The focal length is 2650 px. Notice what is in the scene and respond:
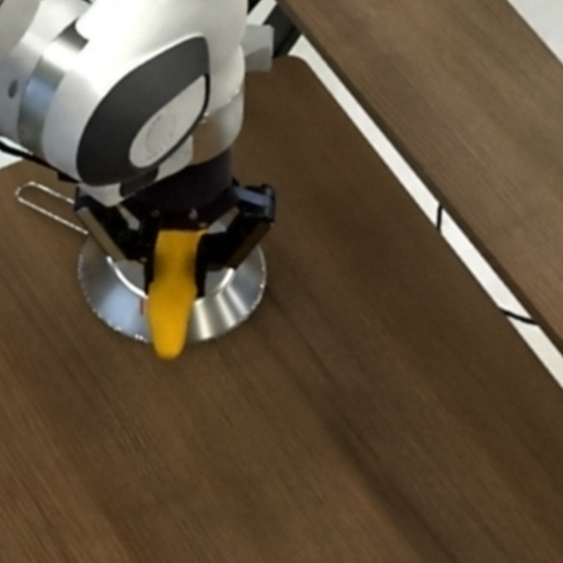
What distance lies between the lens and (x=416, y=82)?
1899mm

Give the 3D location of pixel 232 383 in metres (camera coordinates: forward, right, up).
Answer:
(1.883, -0.035, -0.073)

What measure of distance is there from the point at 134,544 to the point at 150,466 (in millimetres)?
64

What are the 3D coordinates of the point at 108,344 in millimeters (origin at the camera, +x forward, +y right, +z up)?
(1899, -124, -45)

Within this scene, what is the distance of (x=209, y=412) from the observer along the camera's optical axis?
186.7cm

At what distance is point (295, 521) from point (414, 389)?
5.65 inches

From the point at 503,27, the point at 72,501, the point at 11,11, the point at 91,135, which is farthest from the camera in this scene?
the point at 503,27

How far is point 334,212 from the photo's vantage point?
6.516 ft

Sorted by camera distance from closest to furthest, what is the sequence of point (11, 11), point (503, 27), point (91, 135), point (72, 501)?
point (11, 11), point (91, 135), point (72, 501), point (503, 27)

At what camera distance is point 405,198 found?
199.8 cm

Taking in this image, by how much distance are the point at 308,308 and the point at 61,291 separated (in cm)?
18.0

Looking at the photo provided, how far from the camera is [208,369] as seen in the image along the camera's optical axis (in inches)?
74.41

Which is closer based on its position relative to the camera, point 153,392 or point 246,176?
point 153,392

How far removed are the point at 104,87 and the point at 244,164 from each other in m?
0.477

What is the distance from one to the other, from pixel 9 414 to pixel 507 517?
14.00 inches

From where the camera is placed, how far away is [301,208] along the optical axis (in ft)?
6.519

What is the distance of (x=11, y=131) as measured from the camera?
1.579m

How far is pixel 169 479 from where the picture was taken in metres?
1.830

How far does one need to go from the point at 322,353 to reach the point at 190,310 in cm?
12.0

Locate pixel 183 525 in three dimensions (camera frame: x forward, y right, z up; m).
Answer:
(1.807, -0.067, -0.167)

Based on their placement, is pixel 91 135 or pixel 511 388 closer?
pixel 91 135

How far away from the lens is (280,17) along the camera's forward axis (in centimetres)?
207.7

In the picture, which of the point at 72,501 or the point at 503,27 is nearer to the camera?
the point at 72,501
